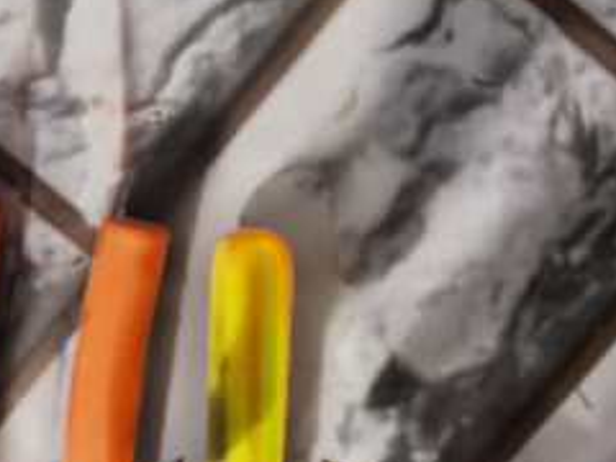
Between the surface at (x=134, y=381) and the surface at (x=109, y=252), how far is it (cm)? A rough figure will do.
3
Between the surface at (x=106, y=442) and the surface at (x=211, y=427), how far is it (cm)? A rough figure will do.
2
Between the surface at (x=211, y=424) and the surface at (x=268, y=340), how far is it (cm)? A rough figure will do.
2
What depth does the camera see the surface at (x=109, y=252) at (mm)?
225
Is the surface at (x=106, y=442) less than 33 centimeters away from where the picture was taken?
yes
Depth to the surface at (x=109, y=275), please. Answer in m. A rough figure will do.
0.22
